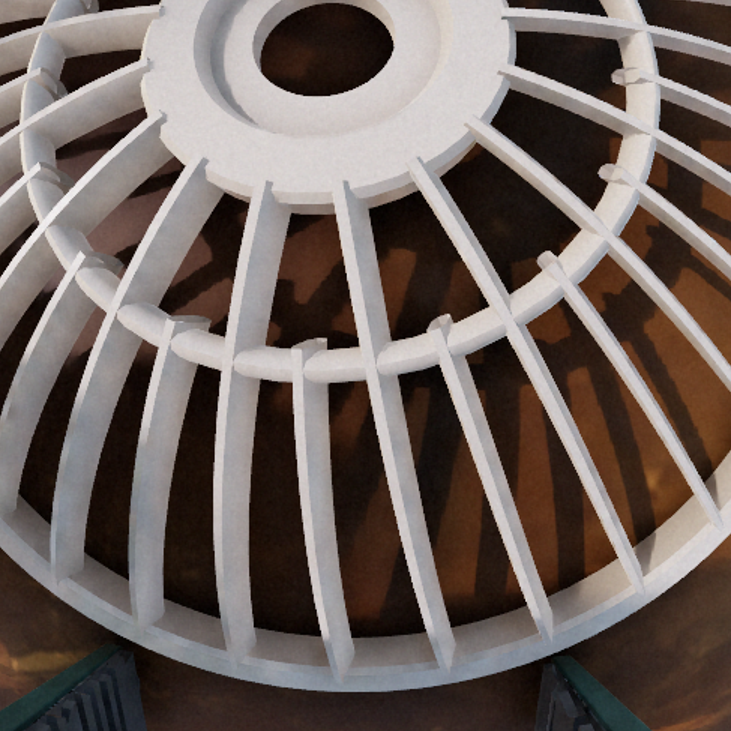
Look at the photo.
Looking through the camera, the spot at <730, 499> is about 6.3 cm away.
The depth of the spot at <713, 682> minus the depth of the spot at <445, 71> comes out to 3.3 cm.
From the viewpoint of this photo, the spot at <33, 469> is 7.4 cm away.
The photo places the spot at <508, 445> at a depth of 7.2 cm.
